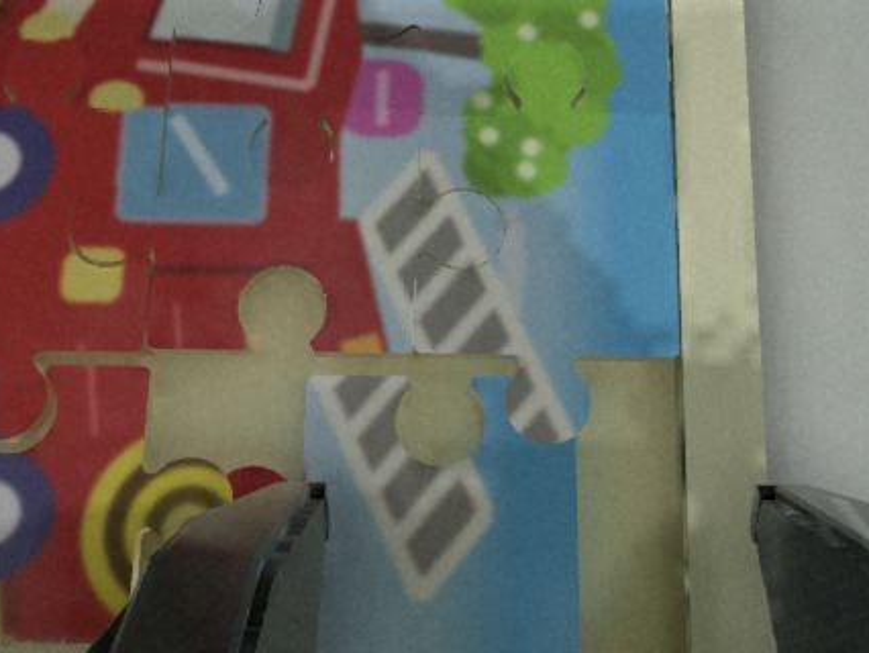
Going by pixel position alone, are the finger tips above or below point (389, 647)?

Above.

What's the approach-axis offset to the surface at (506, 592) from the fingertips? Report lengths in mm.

10

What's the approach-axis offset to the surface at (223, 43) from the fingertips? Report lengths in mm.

50

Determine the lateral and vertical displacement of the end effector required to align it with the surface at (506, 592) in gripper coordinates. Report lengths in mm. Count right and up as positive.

-3, -16

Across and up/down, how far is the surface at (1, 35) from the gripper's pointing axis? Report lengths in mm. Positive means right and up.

-64, 35

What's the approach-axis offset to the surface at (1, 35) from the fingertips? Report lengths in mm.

51

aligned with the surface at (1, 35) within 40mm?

No.

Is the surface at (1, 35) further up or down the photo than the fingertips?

Up.

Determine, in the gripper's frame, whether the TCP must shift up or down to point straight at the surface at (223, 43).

up

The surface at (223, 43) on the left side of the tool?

Yes.

